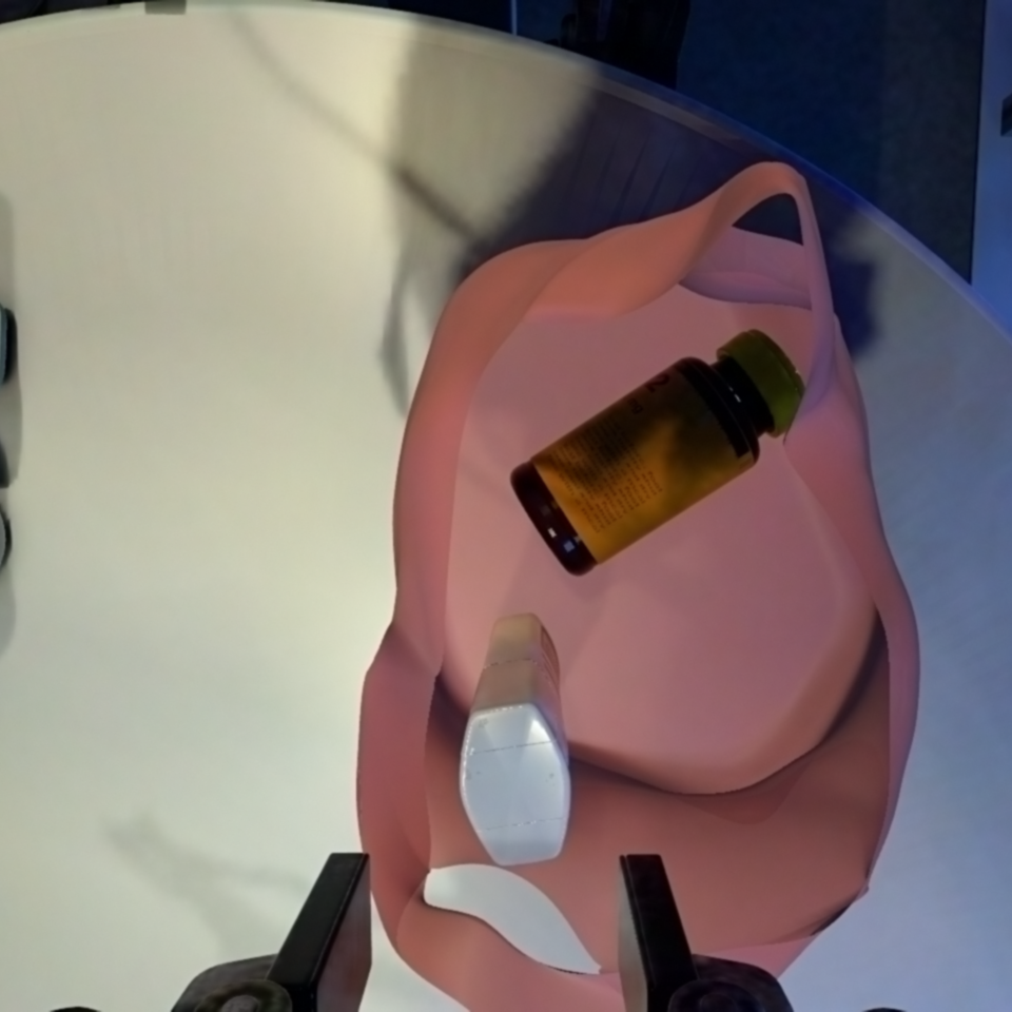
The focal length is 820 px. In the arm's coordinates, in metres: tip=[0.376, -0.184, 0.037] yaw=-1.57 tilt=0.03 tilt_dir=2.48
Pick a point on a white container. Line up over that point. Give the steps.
White container: at (520, 630)
Going straight down, the gripper lands at: (509, 735)
Gap right in the picture ≈ 0.001 m
Gap up in the picture ≈ 0.009 m
Picture right, in the arm's axes = (cos(yaw), sin(yaw)) = (cos(-1.57), sin(-1.57)) = (0.001, -1.000)
Picture up, in the arm's axes = (-sin(yaw), cos(yaw)) = (1.000, 0.001)
Move = gap right × picture right + gap up × picture up = 0.001 × (0.001, -1.000) + 0.009 × (1.000, 0.001) = (0.009, -0.001) m
New position = tip + move = (0.376, -0.184) + (0.009, -0.001) = (0.385, -0.185) m
Distance to move = √(0.009² + (-0.001)²) = 0.009 m
Lined up before moving (within 0.02 m)? 0.009 < 0.02, so yes
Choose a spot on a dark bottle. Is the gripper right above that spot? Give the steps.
Dark bottle: at (589, 489)
Going straight down, the gripper lands at: (509, 735)
Gap right in the picture ≈ 0.026 m
Gap up in the picture ≈ 0.063 m
Picture right, in the arm's axes = (cos(yaw), sin(yaw)) = (cos(-1.57), sin(-1.57)) = (0.001, -1.000)
Picture up, in the arm's axes = (-sin(yaw), cos(yaw)) = (1.000, 0.001)
Move = gap right × picture right + gap up × picture up = 0.026 × (0.001, -1.000) + 0.063 × (1.000, 0.001) = (0.063, -0.026) m
New position = tip + move = (0.376, -0.184) + (0.063, -0.026) = (0.439, -0.210) m
Distance to move = √(0.063² + (-0.026)²) = 0.068 m
Lined up (within 0.02 m)? 0.068 ≥ 0.02, so no
